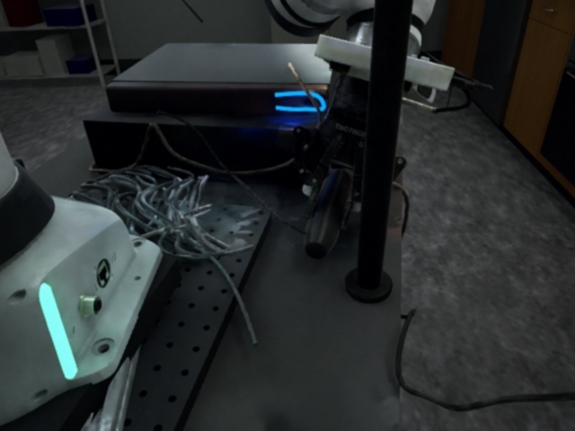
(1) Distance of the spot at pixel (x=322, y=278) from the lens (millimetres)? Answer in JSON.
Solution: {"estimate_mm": 492}
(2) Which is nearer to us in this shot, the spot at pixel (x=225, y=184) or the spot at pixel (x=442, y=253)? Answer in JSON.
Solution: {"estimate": "spot at pixel (x=225, y=184)"}
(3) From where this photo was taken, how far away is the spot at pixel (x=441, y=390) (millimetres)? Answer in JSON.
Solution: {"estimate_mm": 1273}
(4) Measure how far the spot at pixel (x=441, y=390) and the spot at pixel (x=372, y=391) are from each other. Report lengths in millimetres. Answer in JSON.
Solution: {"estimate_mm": 1040}
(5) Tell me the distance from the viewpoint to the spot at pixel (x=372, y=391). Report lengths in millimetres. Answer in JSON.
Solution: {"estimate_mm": 372}
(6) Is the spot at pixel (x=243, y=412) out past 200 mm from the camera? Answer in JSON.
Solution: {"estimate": true}
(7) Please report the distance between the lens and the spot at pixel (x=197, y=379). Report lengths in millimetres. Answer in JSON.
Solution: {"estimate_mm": 370}
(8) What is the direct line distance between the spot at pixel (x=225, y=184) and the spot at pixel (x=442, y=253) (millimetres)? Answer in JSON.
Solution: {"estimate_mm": 1366}
